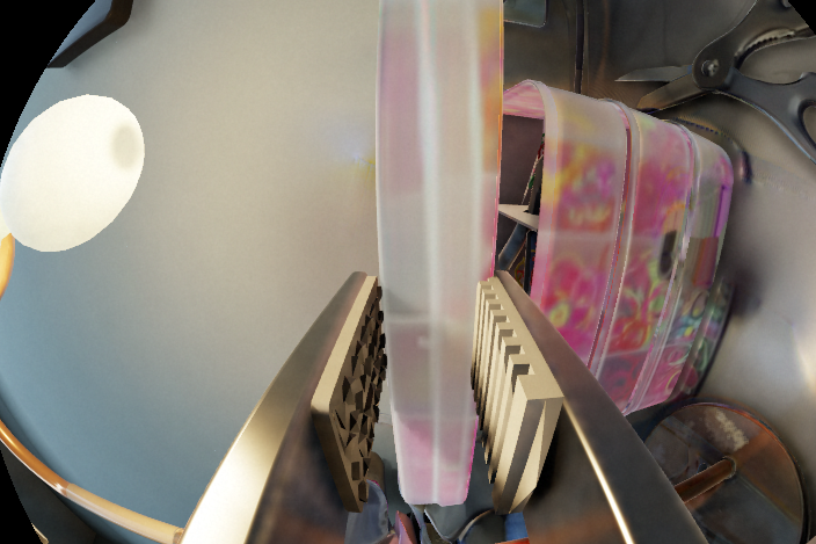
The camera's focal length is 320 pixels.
The black handled scissors is the target. How far do I shift sideways and vertically to align?

143 millimeters to the right, 101 millimeters up

Robot self-check: advance 130 millimeters in gripper direction; still short of the black handled scissors?

no

